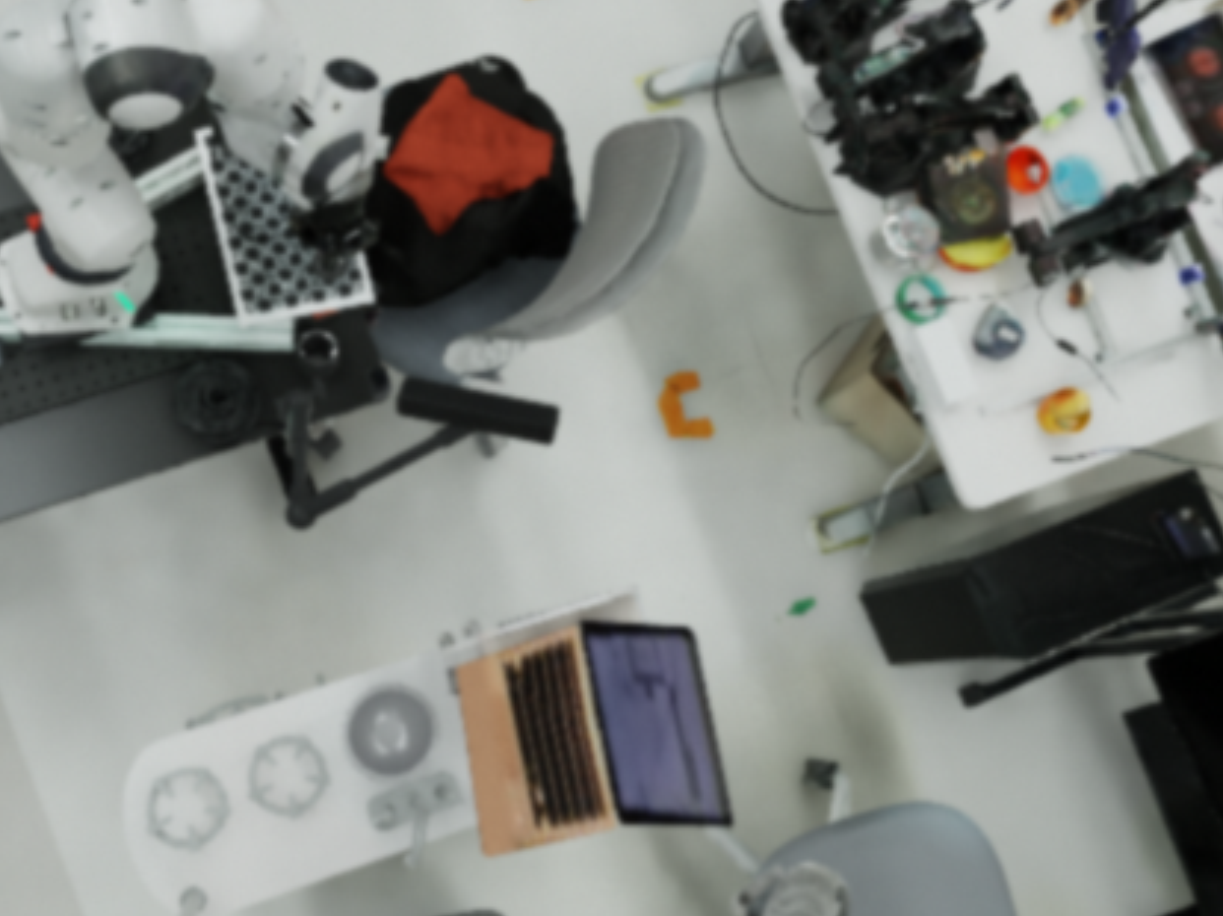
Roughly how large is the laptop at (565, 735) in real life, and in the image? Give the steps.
Physical size: about 34.8 cm
Opposite edges: (467, 750), (711, 715)
Apparent size = sqrt((711 - 467)^2 + (750 - 715)^2) = 246 px
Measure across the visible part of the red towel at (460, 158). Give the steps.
Physical size: about 19.1 cm
Opposite edges: (411, 118), (505, 194)
Apparent size = sqrt((505 - 411)^2 + (194 - 118)^2) = 121 px
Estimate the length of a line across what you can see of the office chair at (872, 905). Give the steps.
Physical size: about 52.4 cm
Opposite edges: (729, 905), (1012, 905)
Apparent size = 1012 - 729 = 283 px
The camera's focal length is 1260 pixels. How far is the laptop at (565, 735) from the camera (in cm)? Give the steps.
Depth = focal length * physical size / apparent size = 1260 * 34.8 / 246 = 178.2 cm
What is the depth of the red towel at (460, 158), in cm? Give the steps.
Depth = focal length * physical size / apparent size = 1260 * 19.1 / 121 = 198.9 cm
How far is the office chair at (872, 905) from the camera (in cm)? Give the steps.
Depth = focal length * physical size / apparent size = 1260 * 52.4 / 283 = 233.3 cm
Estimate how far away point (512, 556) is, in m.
2.704
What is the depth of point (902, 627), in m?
2.632
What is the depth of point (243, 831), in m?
2.089
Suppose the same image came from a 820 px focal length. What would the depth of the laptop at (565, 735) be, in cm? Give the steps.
Depth = focal length * physical size / apparent size = 820 * 34.8 / 246 = 116.0 cm
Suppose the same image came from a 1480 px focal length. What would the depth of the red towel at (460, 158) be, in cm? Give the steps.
Depth = focal length * physical size / apparent size = 1480 * 19.1 / 121 = 233.6 cm
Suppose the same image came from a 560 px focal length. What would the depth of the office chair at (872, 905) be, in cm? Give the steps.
Depth = focal length * physical size / apparent size = 560 * 52.4 / 283 = 103.7 cm
